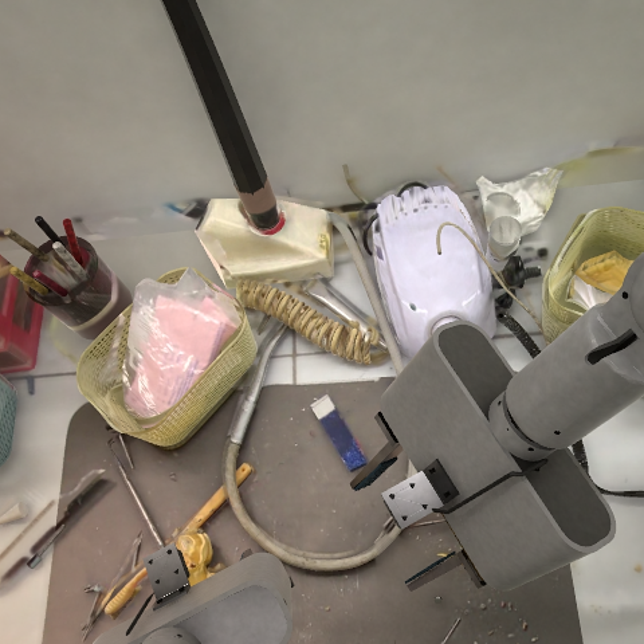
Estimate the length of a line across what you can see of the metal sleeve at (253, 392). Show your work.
Actual size ≈ 13.2 cm
Edges: (232, 441), (284, 323)
Size in pixels = √((284 − 232)² + (441 − 323)²) = 129 px
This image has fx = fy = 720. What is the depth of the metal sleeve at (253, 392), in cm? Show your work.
Depth = focal length × actual size / size in pixels = 720 × 13.2 / 129 = 73.7 cm
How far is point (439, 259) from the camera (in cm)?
68.5
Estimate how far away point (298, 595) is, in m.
0.655
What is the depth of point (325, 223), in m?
0.756
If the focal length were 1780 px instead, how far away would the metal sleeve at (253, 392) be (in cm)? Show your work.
Depth = focal length × actual size / size in pixels = 1780 × 13.2 / 129 = 182.1 cm
